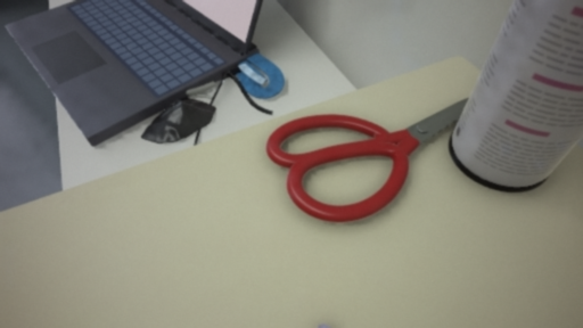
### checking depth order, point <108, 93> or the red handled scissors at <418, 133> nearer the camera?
The red handled scissors at <418, 133>

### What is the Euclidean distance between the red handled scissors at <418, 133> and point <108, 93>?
About 42.1 centimetres

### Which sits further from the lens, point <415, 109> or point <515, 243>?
Point <415, 109>

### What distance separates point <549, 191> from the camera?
About 21.9 centimetres

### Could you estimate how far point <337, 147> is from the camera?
About 23.5 centimetres

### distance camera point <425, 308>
About 17.9 centimetres

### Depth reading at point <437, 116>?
About 25.4 centimetres

